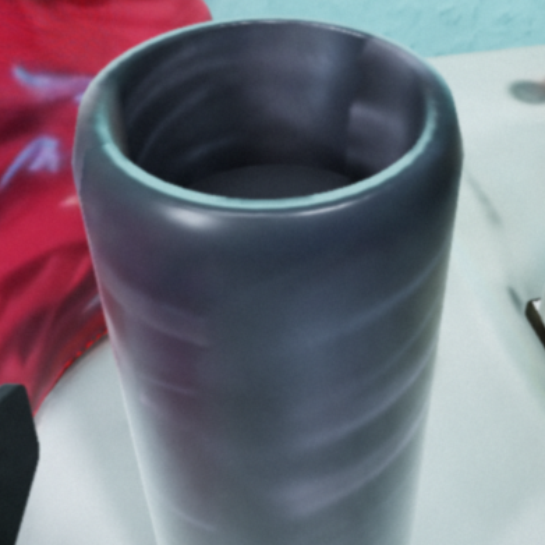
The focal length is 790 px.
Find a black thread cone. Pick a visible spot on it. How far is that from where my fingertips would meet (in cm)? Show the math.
Where the fingertips would meet: at (341, 421), depth: about 11.3 cm
Black thread cone: at (307, 452), depth: about 12.9 cm
Forward = object depth - fingertip depth = 12.9 - 11.3 = 1.6 cm
Right of the fingertips: about -0.5 cm
Down from the fingertips: about 0.9 cm
Straight-line distance = sqrt(forward^2 + right^2 + down^2) = sqrt(1.6^2 + (-0.5)^2 + 0.9^2) = 1.9 cm
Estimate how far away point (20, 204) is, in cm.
27.1
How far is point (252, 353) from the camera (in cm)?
11.3
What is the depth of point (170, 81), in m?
0.14
